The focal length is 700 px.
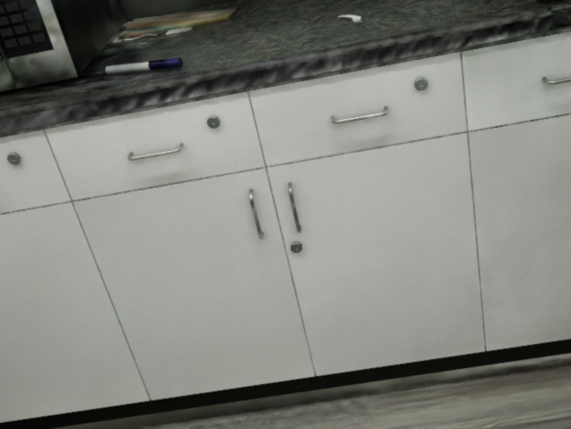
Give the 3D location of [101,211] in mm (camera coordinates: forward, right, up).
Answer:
(1448, -377, 6)

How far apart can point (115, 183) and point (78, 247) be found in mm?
178

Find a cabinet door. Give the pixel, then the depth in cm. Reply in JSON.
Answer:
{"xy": [346, 216], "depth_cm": 144.4}

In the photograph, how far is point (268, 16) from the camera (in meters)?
1.594

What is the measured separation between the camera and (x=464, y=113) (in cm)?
133.1

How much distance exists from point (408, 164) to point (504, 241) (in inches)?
11.00

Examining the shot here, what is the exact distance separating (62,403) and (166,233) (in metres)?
0.560

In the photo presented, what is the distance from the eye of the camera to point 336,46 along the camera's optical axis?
128.2 cm

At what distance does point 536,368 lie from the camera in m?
1.683

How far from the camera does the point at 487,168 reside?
1386 millimetres

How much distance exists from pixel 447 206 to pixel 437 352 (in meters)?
0.383

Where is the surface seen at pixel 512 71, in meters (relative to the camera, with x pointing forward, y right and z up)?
(1.290, 0.420, 0.263)

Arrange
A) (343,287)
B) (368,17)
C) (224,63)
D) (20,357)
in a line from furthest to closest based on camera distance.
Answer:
(20,357)
(343,287)
(368,17)
(224,63)

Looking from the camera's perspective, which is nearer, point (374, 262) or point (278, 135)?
point (278, 135)

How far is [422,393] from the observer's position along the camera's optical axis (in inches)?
66.50

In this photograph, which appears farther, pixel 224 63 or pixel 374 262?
pixel 374 262

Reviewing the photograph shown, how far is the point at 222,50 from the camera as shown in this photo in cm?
141.5

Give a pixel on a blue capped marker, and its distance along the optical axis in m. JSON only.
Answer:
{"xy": [175, 62], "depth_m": 1.357}

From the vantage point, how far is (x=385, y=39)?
1.262 m

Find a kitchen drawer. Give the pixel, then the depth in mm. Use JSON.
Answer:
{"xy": [375, 108], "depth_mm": 1331}
